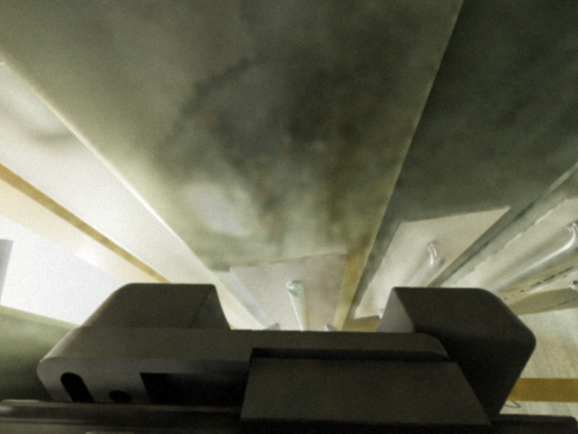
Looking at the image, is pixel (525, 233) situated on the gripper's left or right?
right
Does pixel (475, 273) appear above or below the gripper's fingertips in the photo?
above
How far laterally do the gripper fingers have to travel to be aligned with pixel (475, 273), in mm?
144 millimetres to the right
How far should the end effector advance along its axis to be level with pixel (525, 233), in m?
around 0.031 metres
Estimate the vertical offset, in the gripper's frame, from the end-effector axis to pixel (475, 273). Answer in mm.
10 millimetres down
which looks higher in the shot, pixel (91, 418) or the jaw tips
the jaw tips
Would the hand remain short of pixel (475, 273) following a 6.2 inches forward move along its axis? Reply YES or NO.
NO
